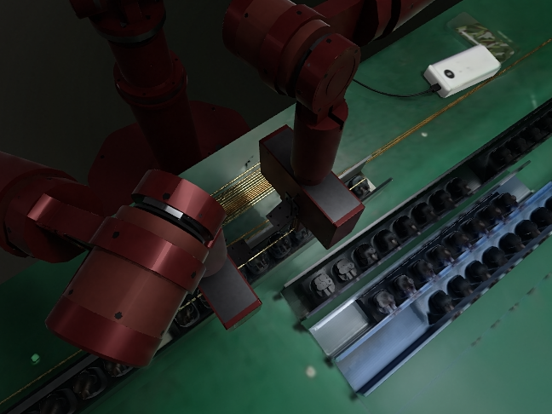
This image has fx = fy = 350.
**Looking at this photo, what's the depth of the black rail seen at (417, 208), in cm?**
About 57.1 cm

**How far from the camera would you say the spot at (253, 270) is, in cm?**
About 52.3 cm

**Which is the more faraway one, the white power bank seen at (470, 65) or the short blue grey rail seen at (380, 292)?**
The white power bank

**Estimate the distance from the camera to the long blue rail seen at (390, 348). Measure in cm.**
About 54.5 cm

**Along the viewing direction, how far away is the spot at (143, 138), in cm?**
About 121.6 cm

